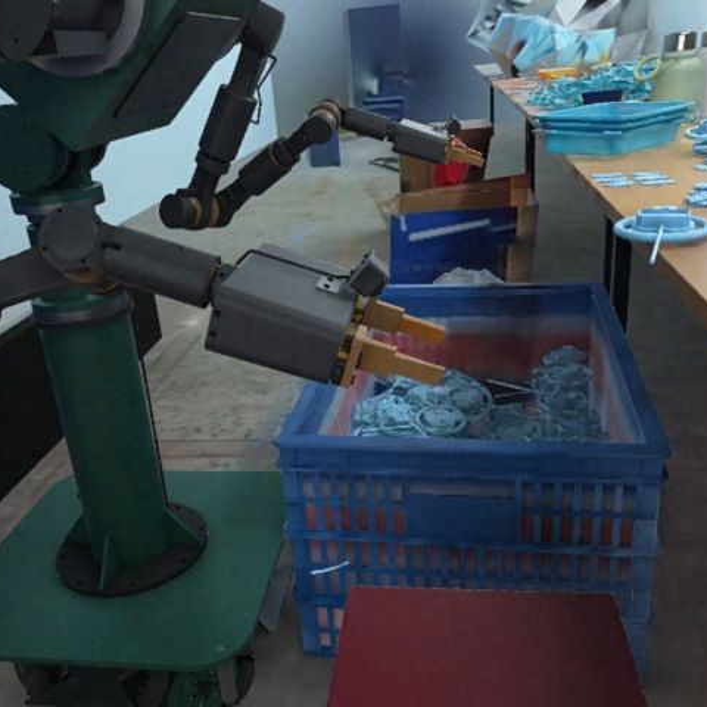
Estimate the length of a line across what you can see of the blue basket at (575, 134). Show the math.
Real span: about 29.4 cm
Opposite edges: (537, 128), (679, 128)
Span in the image = 679 - 537 = 142 px
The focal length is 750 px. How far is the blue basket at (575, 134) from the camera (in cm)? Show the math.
Depth = focal length * real span / span in the image = 750 * 29.4 / 142 = 155.3 cm
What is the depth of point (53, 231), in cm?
55.6
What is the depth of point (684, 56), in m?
1.767
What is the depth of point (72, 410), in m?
1.094
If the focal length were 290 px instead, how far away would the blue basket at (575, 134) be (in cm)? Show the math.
Depth = focal length * real span / span in the image = 290 * 29.4 / 142 = 60.0 cm
